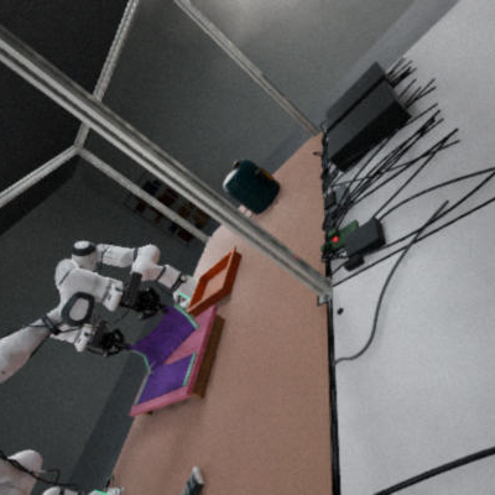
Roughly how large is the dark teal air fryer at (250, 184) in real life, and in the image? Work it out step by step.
True size ≈ 27.4 cm
Endpoints: (231, 170), (272, 201)
Size in pixels = √((272 − 231)² + (201 − 170)²) = 51 px
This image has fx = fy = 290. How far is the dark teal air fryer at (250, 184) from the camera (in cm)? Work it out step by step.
Depth = focal length × true size / size in pixels = 290 × 27.4 / 51 = 155.8 cm
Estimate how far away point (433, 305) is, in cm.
54.6
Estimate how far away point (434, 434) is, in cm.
43.1
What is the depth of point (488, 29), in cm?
91.2
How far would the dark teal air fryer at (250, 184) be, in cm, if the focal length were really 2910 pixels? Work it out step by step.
Depth = focal length × true size / size in pixels = 2910 × 27.4 / 51 = 1563.4 cm
